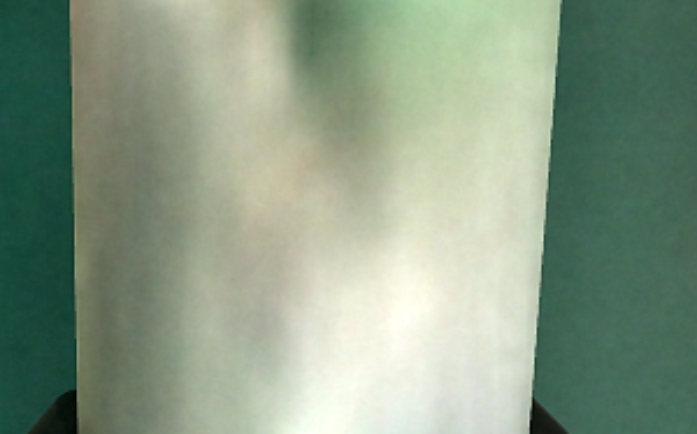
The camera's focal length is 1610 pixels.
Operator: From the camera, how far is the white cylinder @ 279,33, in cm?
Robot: ~7.5 centimeters
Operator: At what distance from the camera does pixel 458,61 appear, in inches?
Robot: ~3.1 inches
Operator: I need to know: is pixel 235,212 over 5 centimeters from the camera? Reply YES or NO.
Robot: YES
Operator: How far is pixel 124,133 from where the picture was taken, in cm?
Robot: ~8.1 centimeters
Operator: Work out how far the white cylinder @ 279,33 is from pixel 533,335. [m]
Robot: ~0.025 meters
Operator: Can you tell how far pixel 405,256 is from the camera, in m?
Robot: ~0.080 meters
